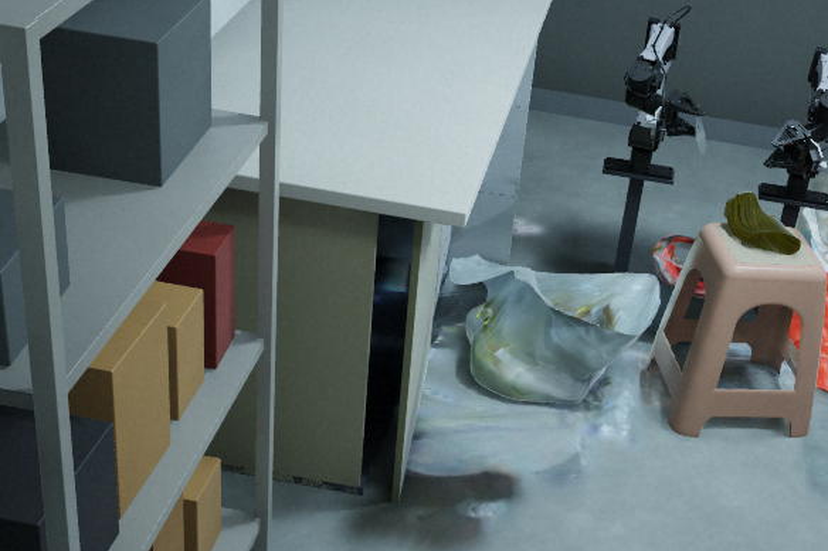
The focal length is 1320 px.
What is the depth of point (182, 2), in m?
2.112
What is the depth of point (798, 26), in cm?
492.4
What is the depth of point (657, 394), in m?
3.636
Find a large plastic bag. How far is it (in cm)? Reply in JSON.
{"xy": [546, 361], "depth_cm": 349.6}
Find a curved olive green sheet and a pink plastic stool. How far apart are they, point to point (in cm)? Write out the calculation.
Curved olive green sheet: at (747, 214), depth ≈ 341.1 cm
Pink plastic stool: at (726, 283), depth ≈ 330.1 cm
Difference in the image plane ≈ 19.7 cm
Depth difference = 341.1 − 330.1 = 11.0 cm
Total distance = √(difference in the image plane² + depth difference²) = √(19.7² + 11.0²) = 22.6 cm
